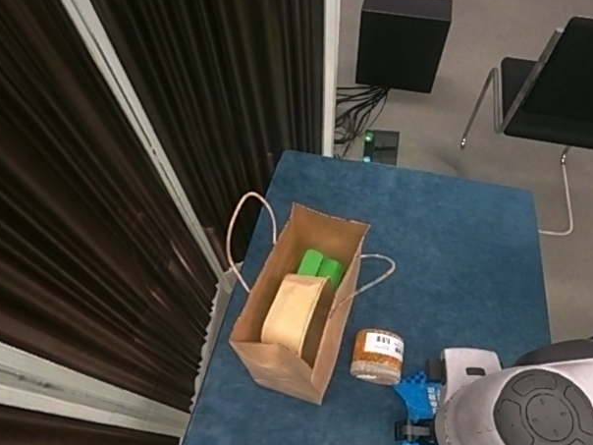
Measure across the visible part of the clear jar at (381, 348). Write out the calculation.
Actual span ≈ 7.7 cm
Opposite edges: (355, 343), (402, 352)
Span in the image = √((402 − 355)² + (352 − 343)²) = 48 px
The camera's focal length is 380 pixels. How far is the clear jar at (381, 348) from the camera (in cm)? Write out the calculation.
Depth = focal length × actual span ÷ span in the image = 380 × 7.7 ÷ 48 = 61.0 cm
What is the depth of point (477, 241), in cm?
81.2
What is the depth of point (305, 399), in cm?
63.7
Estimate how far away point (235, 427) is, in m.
0.62
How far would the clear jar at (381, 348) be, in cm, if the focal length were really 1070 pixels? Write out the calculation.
Depth = focal length × actual span ÷ span in the image = 1070 × 7.7 ÷ 48 = 171.6 cm
